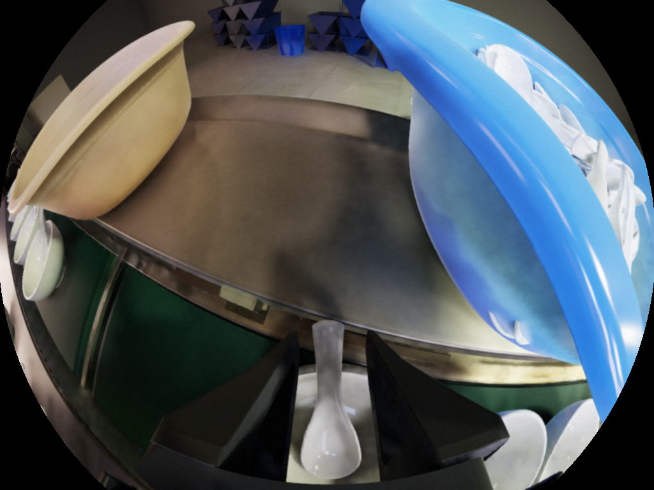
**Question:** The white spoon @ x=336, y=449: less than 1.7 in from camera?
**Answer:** No.

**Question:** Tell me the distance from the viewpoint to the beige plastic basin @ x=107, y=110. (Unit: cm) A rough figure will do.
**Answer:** Approximately 8 cm.

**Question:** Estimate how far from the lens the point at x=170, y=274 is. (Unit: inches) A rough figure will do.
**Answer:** Approximately 7 in.

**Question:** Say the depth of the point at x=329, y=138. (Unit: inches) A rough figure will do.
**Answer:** Approximately 7 in.

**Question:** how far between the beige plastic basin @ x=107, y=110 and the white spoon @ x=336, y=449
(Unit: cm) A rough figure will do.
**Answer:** Approximately 27 cm.

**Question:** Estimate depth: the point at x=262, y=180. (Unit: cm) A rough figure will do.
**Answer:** Approximately 16 cm.

